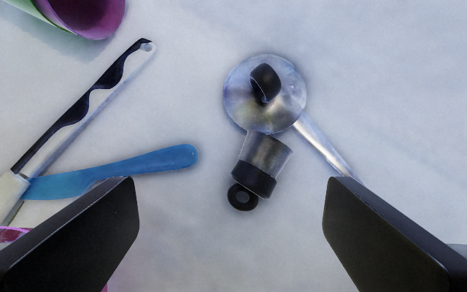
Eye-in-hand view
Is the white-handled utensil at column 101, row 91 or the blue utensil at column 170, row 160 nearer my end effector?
the blue utensil
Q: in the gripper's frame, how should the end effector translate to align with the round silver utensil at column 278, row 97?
4.1 cm to the right, then 3.2 cm up
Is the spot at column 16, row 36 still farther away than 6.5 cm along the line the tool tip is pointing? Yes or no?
yes
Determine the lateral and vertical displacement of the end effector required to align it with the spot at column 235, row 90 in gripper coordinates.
0.3 cm to the right, then 3.7 cm up
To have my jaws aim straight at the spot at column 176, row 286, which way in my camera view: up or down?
down
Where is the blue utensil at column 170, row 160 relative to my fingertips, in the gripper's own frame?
5.4 cm to the left, then 2.2 cm down, then 10.1 cm forward
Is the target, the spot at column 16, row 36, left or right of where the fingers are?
left
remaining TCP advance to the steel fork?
11.8 cm
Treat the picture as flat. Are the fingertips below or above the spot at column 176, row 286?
above
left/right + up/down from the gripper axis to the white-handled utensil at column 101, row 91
12.0 cm to the left, then 3.7 cm up
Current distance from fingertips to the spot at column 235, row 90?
12.9 cm
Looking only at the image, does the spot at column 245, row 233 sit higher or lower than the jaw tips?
lower
